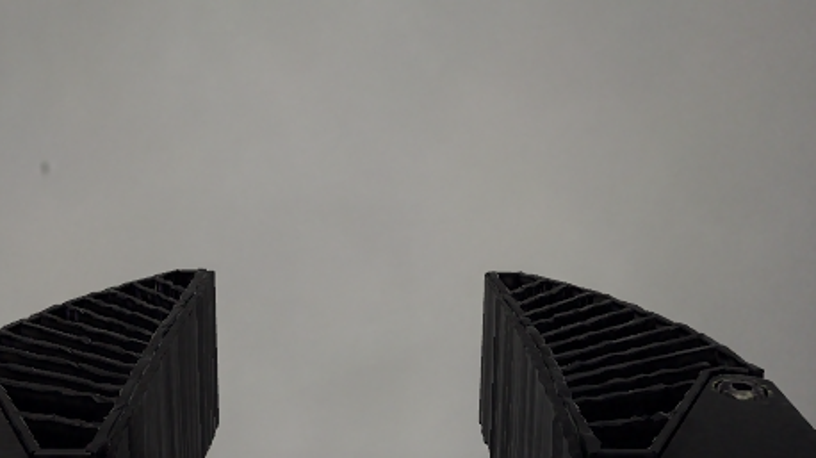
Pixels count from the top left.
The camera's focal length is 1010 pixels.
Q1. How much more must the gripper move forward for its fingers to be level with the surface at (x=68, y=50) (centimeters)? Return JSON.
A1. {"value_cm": 24.4}

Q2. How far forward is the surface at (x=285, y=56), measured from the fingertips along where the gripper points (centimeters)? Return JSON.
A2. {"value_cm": 20.6}

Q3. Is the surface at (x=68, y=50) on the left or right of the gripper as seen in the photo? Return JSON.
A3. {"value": "left"}

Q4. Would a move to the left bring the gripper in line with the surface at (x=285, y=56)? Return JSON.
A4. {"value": true}

